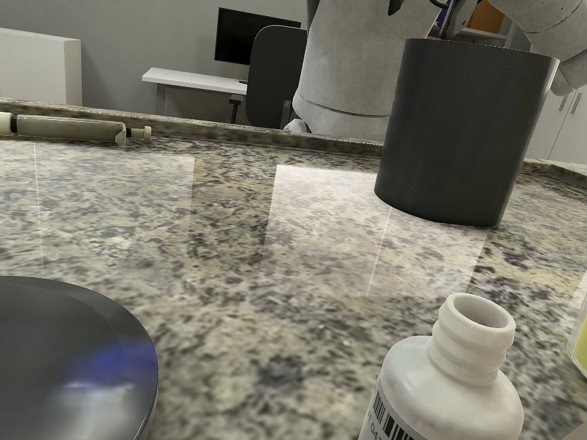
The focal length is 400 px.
How far from the dark grey container at (479, 142) is the white bottle at (431, 426)? 0.314 m.
Is it the case that pixel (137, 380) lies farther from the camera than the dark grey container at (479, 142)? No.
Estimate how far from the lens the white bottle at (431, 426) is. 0.105 m.
Is the camera more than 0.55 m away from pixel (297, 208)? No.
